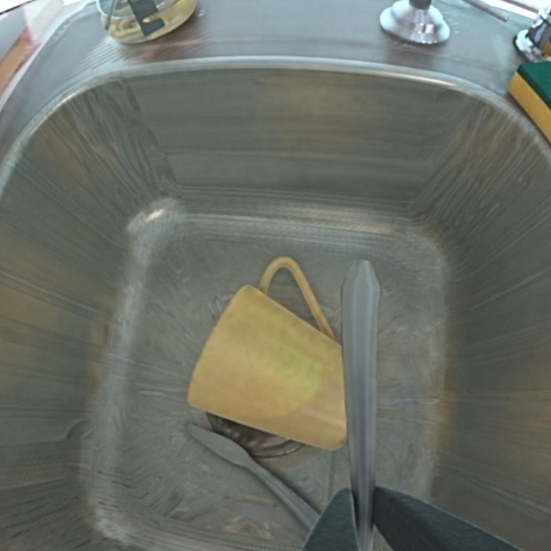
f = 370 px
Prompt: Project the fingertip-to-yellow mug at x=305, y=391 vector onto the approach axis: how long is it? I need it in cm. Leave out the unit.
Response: 11.5

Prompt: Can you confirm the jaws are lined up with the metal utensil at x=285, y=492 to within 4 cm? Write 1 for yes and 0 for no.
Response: 0

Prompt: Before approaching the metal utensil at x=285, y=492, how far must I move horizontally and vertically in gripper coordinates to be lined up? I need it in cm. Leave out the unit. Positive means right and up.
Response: (-2.9, -7.4)

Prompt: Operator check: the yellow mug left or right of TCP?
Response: left

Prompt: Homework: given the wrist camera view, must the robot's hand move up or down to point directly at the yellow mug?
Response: up

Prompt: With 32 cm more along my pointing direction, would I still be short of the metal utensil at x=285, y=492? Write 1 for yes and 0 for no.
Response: 0

